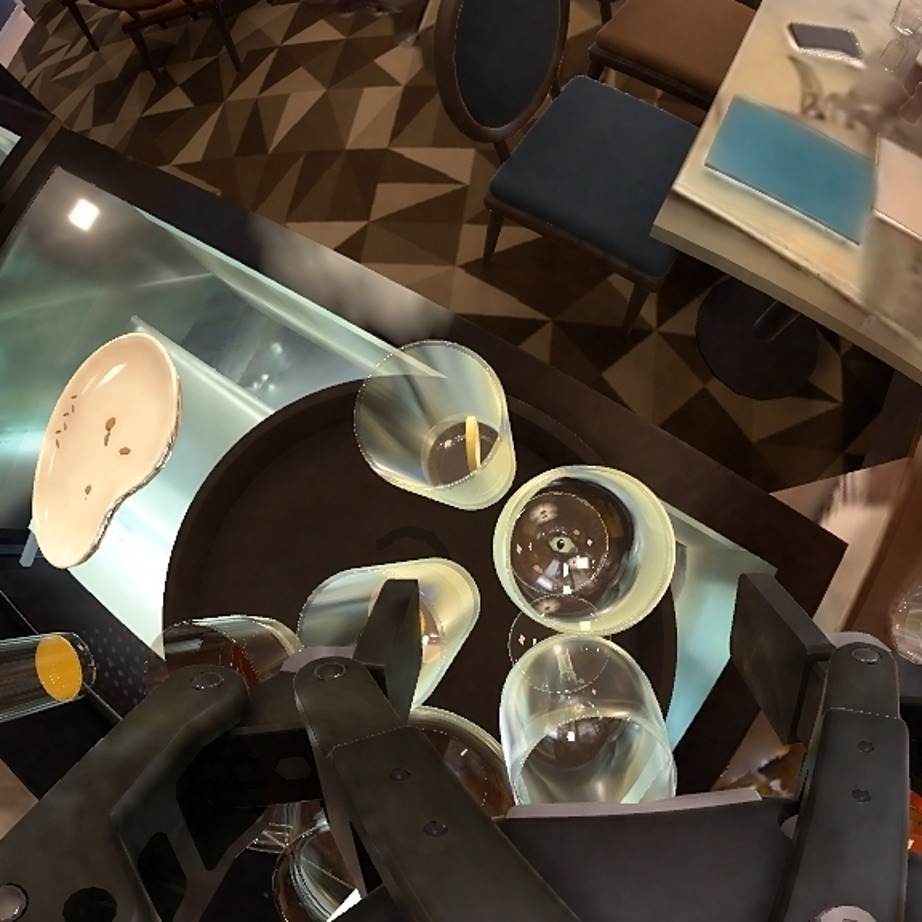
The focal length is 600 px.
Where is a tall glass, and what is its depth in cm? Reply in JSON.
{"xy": [431, 400], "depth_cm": 30.7}
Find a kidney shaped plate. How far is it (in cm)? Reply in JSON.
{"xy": [82, 452], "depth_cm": 38.7}
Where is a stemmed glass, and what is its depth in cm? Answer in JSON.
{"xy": [585, 530], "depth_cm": 27.0}
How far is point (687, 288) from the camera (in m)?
1.68
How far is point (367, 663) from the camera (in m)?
0.09
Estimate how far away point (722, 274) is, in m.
1.68
